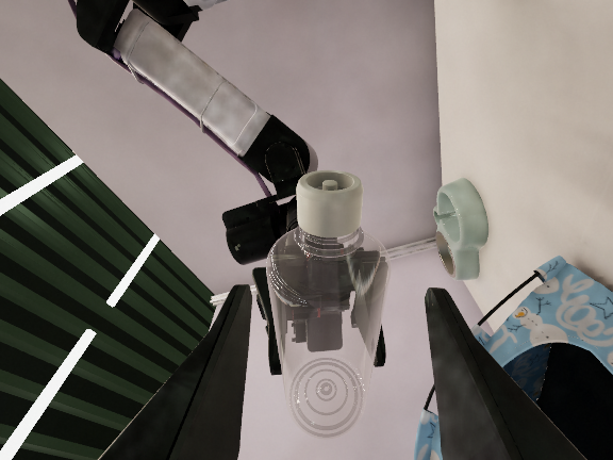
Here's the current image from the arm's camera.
Input: Need depth of the clear plastic bottle at (327,376) from the camera.
Output: Roughly 124 millimetres from the viewpoint.
Input: Estimate how far from the lens the point at (231,206) is.
Output: 845 millimetres or so.
Input: I want to know how far the point at (445,171) is from the camera.
Output: 657 millimetres or so.
Input: How far does the camera sit from the point at (156,459)?
Output: 75 millimetres, roughly.
Input: Find the depth of the pale green container at (459,210).
Output: About 513 millimetres.
Input: Next, the distance between the point at (445,171) and the pale green container at (459,210).
Output: approx 190 millimetres
Input: Looking at this photo, what's the depth of the point at (286,195)?
Output: Around 277 millimetres.
